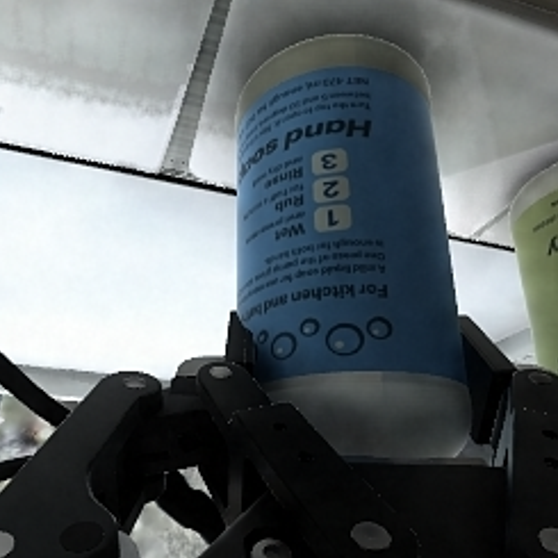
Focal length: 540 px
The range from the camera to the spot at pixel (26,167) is 225 mm.
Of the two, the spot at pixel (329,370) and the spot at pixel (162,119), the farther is the spot at pixel (162,119).
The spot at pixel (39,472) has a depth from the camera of 79 mm.
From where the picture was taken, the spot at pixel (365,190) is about 145 mm away.
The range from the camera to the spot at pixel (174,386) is 120 mm.
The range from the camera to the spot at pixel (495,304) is 350 mm.
